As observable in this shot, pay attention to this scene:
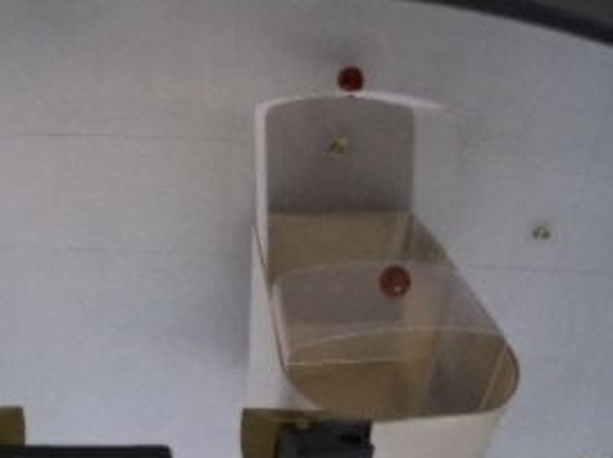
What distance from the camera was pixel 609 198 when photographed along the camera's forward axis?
1.585 feet

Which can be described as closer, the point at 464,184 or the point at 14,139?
the point at 14,139

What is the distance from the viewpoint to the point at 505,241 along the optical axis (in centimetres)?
48.2

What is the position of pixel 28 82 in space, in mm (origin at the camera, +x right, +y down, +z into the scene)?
(-177, -100, 348)

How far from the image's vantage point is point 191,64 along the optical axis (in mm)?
367

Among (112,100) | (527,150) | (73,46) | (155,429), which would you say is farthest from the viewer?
(155,429)

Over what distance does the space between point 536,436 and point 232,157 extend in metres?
0.48

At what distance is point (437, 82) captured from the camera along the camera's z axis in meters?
0.41

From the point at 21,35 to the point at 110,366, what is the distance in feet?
0.93

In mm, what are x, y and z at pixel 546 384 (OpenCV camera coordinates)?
(261, 154, 582)

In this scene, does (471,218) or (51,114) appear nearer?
(51,114)

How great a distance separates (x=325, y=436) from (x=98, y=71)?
0.30 m

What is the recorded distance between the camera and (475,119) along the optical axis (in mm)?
425

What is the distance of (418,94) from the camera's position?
0.41 m

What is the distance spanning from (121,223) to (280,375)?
19.7cm

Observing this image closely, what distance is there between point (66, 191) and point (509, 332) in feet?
1.34

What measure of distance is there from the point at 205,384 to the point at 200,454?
0.10m

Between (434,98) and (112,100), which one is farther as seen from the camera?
(434,98)

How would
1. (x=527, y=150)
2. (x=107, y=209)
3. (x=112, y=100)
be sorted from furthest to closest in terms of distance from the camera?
(x=527, y=150) > (x=107, y=209) > (x=112, y=100)

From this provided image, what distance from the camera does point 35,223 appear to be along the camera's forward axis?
1.299 ft

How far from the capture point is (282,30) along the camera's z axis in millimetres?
369

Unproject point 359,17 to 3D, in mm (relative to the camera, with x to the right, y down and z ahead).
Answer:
(40, -138, 374)

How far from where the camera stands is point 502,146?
1.442 ft
